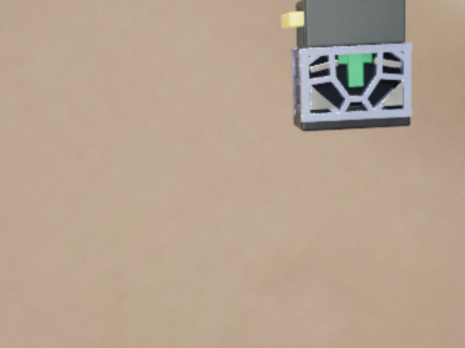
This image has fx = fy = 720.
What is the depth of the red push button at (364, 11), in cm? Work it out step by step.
True size: about 3.4 cm
Opposite edges: (293, 11), (405, 11)
Apparent size = 405 - 293 = 112 px
Depth = focal length * true size / apparent size = 720 * 3.4 / 112 = 21.9 cm
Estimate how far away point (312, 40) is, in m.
0.221
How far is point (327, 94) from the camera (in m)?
0.228
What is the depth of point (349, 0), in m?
0.219
